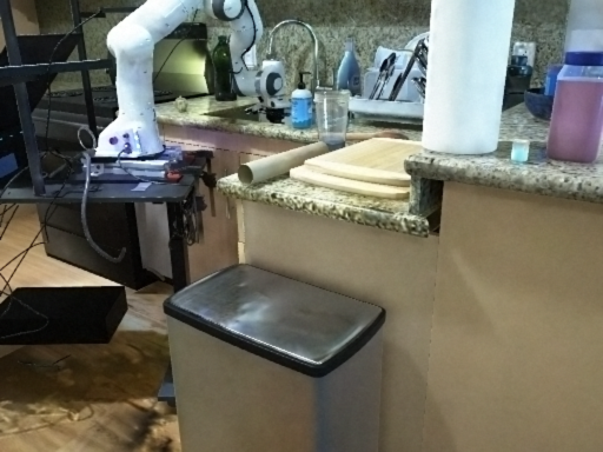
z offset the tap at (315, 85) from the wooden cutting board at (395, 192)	122.9cm
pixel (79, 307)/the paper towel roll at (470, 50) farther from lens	pixel (79, 307)
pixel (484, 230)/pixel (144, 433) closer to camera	pixel (484, 230)
